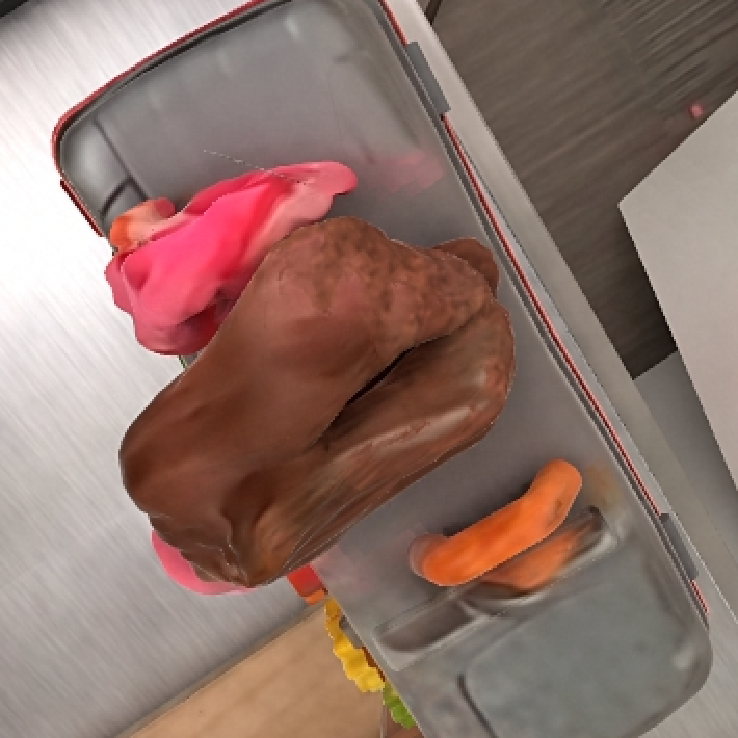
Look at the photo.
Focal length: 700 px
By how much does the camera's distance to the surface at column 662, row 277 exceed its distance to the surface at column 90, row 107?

63 cm

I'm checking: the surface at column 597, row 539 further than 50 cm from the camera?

no

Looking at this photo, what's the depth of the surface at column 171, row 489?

16 cm

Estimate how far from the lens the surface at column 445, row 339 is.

16 cm

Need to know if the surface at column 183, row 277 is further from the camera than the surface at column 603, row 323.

no

